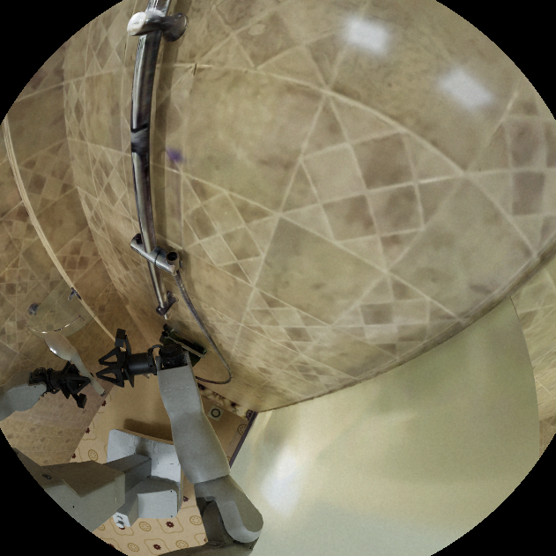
In this image, the depth of the glass corner shelf @ <52, 315> is roughly 49.1cm.
From the viewpoint of this photo, the slide bracket holder @ <160, 254> is 34.4cm away.
The estimated distance from the glass corner shelf @ <52, 315> to the metal shower hose @ <189, 302> is 64.9cm.
Along the camera's viewing axis, the metal shower hose @ <189, 302> is 44.2cm out.
The shower slide rail @ <142, 162> lies at a distance from the slide bracket holder @ <160, 254> of about 16.9cm.
The picture puts the shower slide rail @ <142, 162> at a depth of 21.6cm.
The range from the camera to point <187, 374> is 44.8cm.
